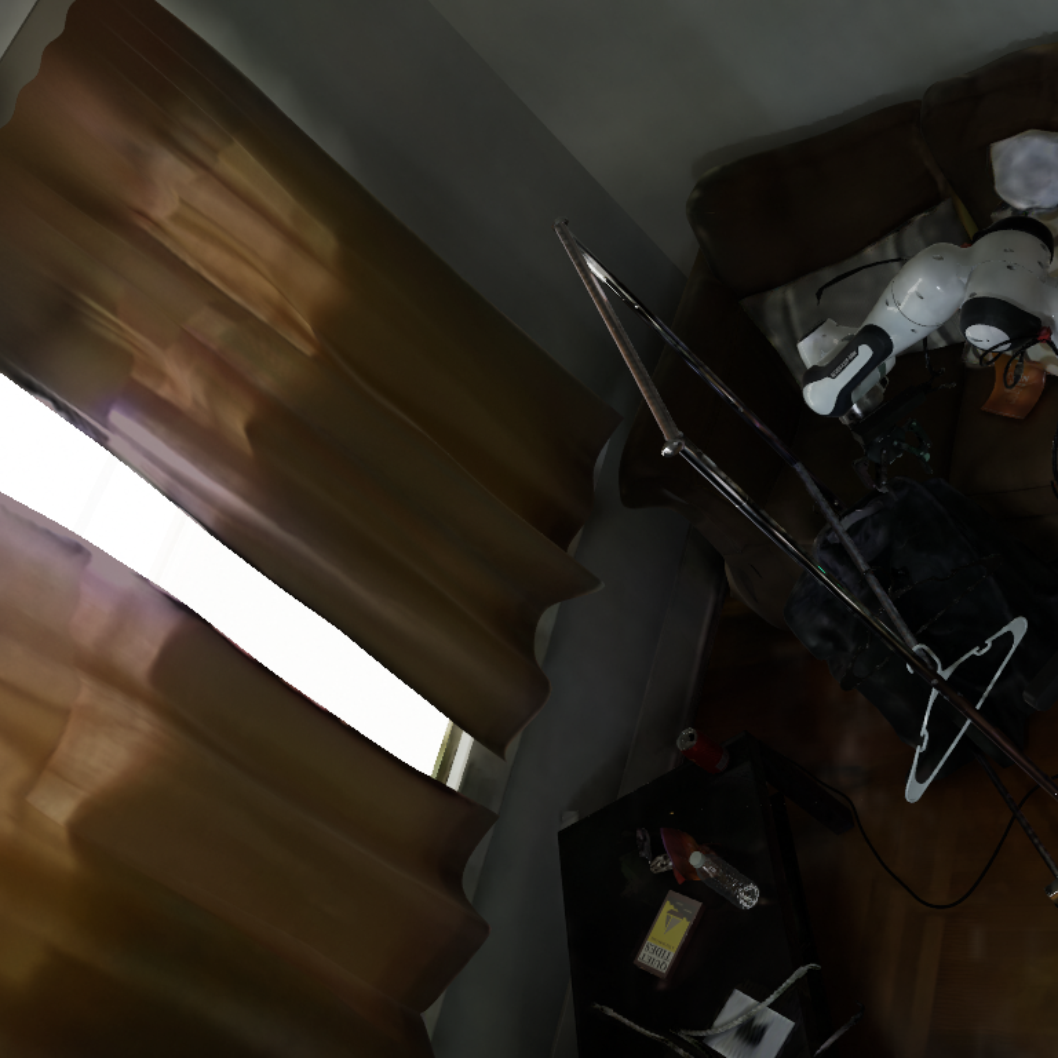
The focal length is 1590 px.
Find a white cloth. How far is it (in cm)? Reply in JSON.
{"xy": [1039, 178], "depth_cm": 356.2}
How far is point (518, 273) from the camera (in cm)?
420.7
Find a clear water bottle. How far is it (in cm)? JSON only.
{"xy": [743, 889], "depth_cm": 330.0}
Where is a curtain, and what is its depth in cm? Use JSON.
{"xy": [331, 462], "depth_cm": 342.7}
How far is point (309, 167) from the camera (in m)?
3.482
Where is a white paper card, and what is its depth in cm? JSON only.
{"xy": [761, 1032], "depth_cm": 314.8}
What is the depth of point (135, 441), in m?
3.024
